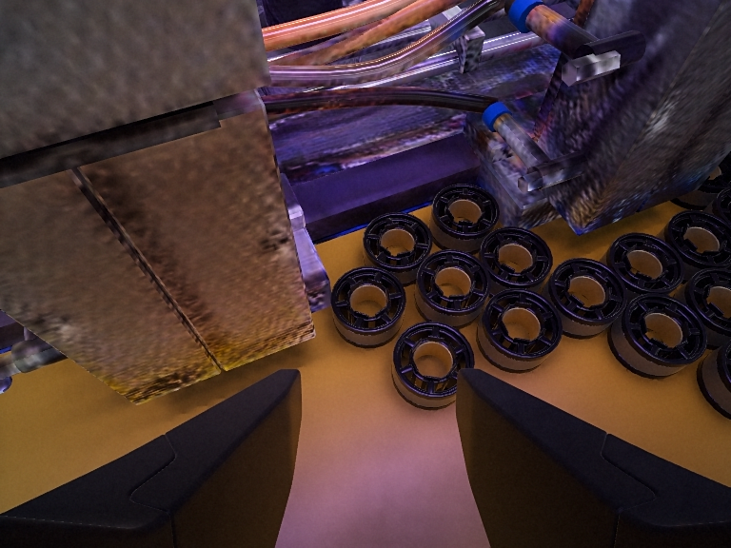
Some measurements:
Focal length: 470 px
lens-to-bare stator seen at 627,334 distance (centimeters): 15.5
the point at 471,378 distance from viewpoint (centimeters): 8.6
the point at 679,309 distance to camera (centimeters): 16.1
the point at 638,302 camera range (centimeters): 16.2
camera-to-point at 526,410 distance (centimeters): 6.9
